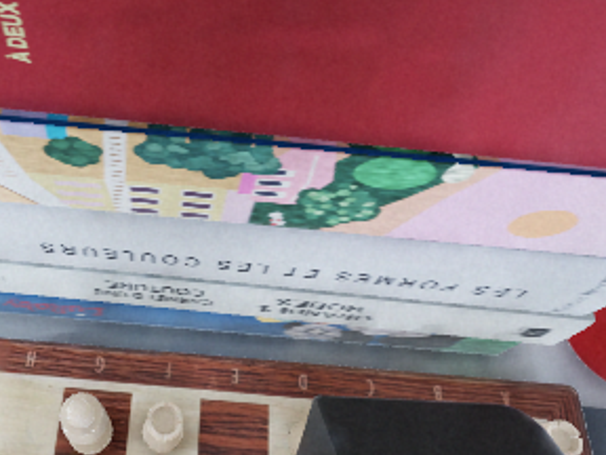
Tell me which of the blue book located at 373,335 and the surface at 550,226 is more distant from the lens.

The blue book located at 373,335 is the more distant one.

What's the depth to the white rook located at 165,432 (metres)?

It's 0.223 m away.

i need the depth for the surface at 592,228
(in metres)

It's roughly 0.220 m from the lens.

